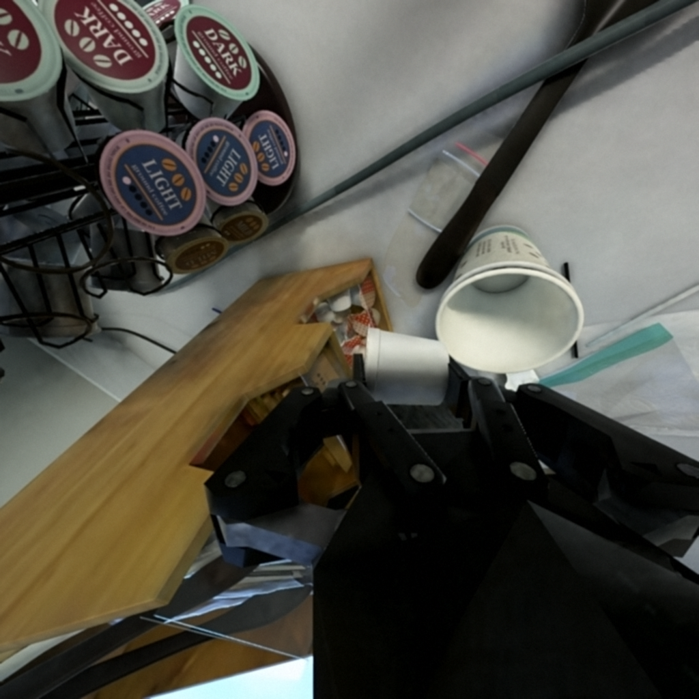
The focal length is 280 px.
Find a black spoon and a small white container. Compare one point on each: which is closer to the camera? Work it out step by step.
Black spoon: pixel (534, 116), depth ≈ 18.9 cm
Small white container: pixel (393, 354), depth ≈ 14.8 cm
Comparison: 14.8 < 18.9
Closer to the camera: small white container
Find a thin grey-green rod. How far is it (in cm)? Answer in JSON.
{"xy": [603, 41], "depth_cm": 16.0}
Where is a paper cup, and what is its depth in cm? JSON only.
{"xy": [525, 338], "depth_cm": 22.6}
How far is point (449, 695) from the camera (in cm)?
3.0
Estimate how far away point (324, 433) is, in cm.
11.8
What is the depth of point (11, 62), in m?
0.106
